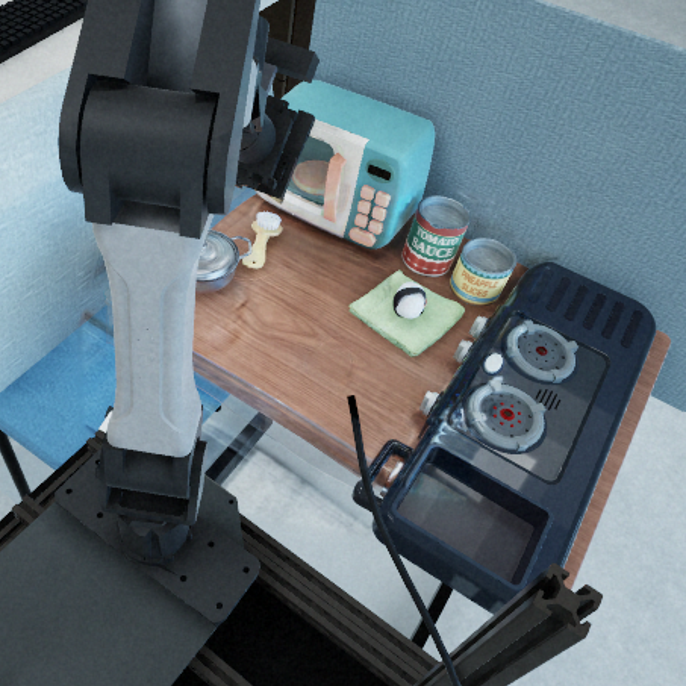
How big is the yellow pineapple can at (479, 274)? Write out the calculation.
Actual size ≈ 8.9 cm
Opposite edges: (466, 302), (497, 240)
Size in the image = √((497 − 466)² + (302 − 240)²) = 69 px
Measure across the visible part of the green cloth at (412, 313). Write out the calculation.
Actual size ≈ 10.5 cm
Opposite edges: (376, 287), (442, 335)
Size in the image = √((442 − 376)² + (335 − 287)²) = 82 px
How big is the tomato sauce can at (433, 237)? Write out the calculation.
Actual size ≈ 10.4 cm
Opposite edges: (418, 274), (450, 198)
Size in the image = √((450 − 418)² + (274 − 198)²) = 82 px
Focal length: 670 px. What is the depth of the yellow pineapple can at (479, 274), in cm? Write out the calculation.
Depth = focal length × actual size / size in the image = 670 × 8.9 / 69 = 86.4 cm
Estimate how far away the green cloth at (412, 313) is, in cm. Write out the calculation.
Depth = focal length × actual size / size in the image = 670 × 10.5 / 82 = 85.8 cm
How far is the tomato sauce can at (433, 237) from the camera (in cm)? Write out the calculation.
Depth = focal length × actual size / size in the image = 670 × 10.4 / 82 = 85.0 cm
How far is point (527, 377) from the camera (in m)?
0.747
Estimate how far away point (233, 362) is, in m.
0.780
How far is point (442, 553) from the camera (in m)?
0.612
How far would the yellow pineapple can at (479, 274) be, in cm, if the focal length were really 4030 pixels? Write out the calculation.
Depth = focal length × actual size / size in the image = 4030 × 8.9 / 69 = 519.8 cm
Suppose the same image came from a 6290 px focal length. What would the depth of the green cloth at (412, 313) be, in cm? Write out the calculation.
Depth = focal length × actual size / size in the image = 6290 × 10.5 / 82 = 805.4 cm
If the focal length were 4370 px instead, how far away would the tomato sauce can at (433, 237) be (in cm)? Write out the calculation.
Depth = focal length × actual size / size in the image = 4370 × 10.4 / 82 = 554.2 cm
